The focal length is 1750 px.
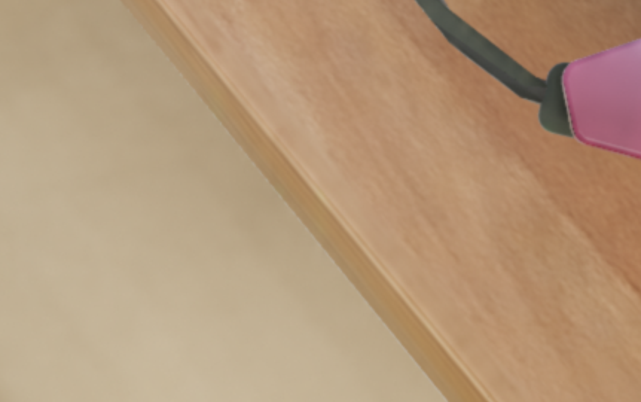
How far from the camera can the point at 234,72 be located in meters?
0.456

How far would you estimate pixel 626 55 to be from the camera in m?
0.273

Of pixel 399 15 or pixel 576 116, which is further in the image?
pixel 399 15

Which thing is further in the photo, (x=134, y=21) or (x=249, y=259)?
(x=134, y=21)

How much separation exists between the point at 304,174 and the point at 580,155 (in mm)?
71

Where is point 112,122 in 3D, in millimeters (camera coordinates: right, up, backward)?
(-79, 30, -665)

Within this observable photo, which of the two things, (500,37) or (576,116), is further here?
(500,37)

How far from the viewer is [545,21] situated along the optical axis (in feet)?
1.532

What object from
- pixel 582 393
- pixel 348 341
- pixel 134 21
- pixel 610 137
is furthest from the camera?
pixel 134 21

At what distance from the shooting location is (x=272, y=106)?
1.480 ft

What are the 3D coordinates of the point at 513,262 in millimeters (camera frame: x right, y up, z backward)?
(48, -15, -432)

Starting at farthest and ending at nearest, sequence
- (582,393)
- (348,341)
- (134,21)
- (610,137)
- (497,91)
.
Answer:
(134,21) → (348,341) → (497,91) → (582,393) → (610,137)

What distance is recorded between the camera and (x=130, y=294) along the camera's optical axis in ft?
2.070

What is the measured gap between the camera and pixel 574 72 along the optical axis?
0.273 m

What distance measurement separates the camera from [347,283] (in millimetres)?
636

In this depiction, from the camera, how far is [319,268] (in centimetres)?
63.9

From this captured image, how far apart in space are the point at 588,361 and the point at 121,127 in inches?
11.38

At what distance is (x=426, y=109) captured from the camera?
1.484 feet

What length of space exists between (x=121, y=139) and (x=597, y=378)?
11.39 inches

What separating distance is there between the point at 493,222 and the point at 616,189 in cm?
3.3

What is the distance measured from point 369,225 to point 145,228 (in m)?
0.222

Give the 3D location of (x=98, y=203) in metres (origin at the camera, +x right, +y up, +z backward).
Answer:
(-0.082, -0.001, -0.648)
